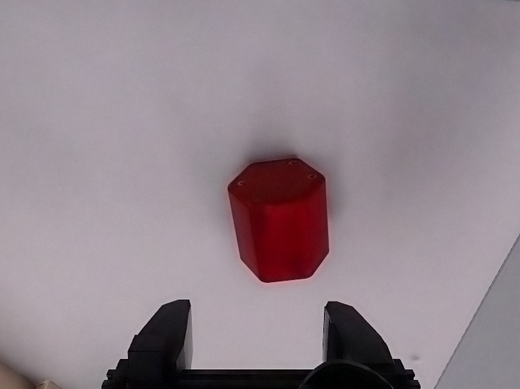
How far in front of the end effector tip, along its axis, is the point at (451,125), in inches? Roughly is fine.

2 in

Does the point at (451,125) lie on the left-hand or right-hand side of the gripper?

Right

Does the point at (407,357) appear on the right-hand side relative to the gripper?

Yep

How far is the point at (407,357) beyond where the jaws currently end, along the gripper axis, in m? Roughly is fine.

0.10 m

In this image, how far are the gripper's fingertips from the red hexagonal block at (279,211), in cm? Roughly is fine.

5 cm

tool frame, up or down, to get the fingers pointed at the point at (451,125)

Up

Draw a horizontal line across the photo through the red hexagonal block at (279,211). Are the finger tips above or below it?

Below

